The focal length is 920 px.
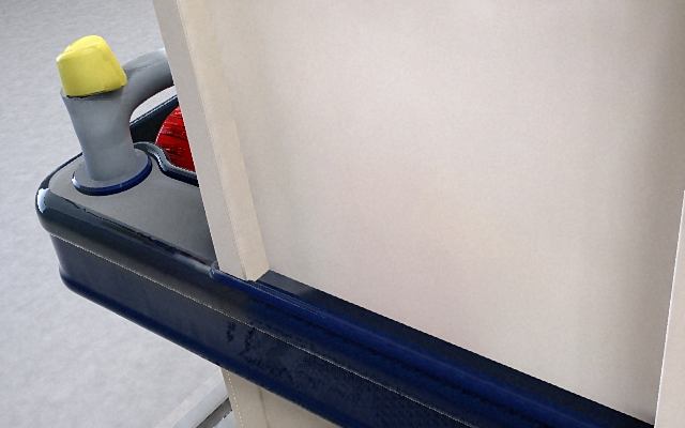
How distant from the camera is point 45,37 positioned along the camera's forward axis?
75.93 inches

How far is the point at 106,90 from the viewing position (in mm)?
330

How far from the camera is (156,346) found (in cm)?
108.4

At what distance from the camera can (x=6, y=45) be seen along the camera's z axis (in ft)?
6.306

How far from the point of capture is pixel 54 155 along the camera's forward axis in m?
1.501

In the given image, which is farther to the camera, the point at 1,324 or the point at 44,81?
the point at 44,81

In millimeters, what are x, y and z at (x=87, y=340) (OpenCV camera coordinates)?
(-308, 153, 1108)

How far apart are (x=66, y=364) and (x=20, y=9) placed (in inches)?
49.96

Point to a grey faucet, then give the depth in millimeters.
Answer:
(97, 121), 338 millimeters

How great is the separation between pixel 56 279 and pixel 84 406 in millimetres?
255

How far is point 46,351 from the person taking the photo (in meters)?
1.102

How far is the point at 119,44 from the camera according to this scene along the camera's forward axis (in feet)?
6.066

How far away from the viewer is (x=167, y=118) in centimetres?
39.2

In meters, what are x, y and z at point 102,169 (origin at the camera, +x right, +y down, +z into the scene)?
(-0.092, -0.017, 0.351)

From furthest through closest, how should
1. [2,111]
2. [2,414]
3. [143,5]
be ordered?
[143,5], [2,111], [2,414]

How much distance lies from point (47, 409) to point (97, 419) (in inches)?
2.63

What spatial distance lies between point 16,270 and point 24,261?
1.9 cm
